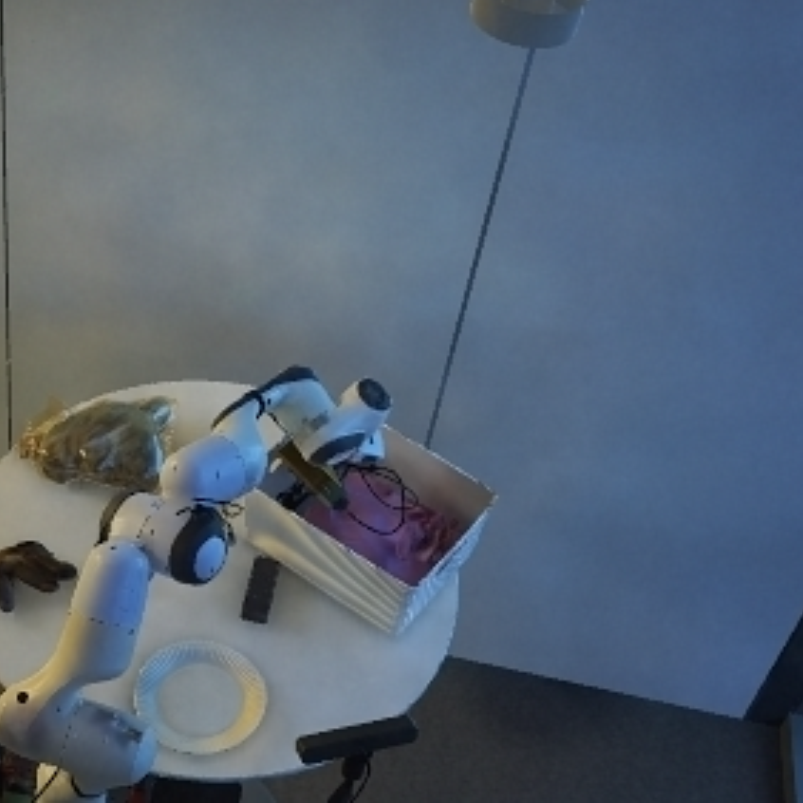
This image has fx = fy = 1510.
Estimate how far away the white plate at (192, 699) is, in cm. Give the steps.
Physical size ~ 22.7 cm
Edge pixels: (133, 697), (267, 697)
Size in the image = 267 - 133 = 134 px
Depth = focal length * physical size / size in the image = 1510 * 22.7 / 134 = 255.8 cm
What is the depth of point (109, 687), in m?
2.568
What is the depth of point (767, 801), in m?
3.815
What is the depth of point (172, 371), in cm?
347.9
